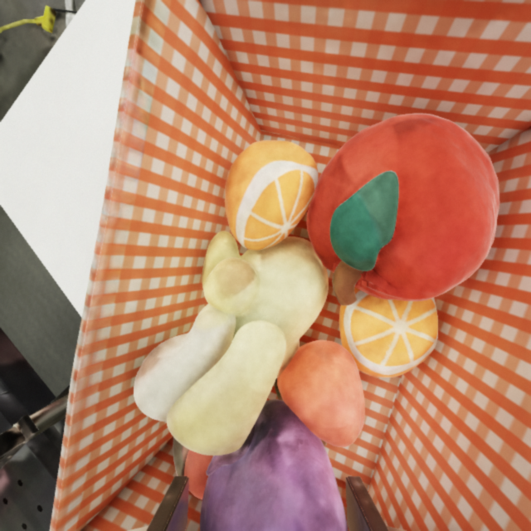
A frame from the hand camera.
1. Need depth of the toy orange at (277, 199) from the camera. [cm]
About 12.4 centimetres.
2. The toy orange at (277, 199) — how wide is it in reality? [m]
About 0.045 metres.
